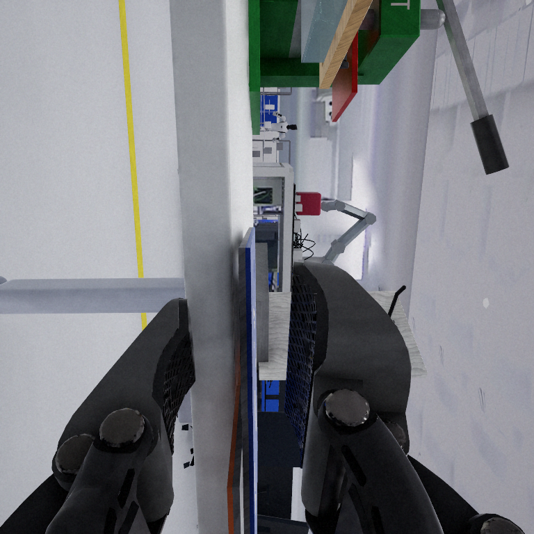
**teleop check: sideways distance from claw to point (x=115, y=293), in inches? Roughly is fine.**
It's 6in left.

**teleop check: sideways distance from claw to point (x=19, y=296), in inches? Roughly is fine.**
It's 10in left.

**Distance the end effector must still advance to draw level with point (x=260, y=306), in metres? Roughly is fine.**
Looks like 0.24m.

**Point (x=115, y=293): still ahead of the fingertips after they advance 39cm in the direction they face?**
Nope.

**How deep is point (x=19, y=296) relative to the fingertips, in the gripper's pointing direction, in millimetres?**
232mm from the fingertips.

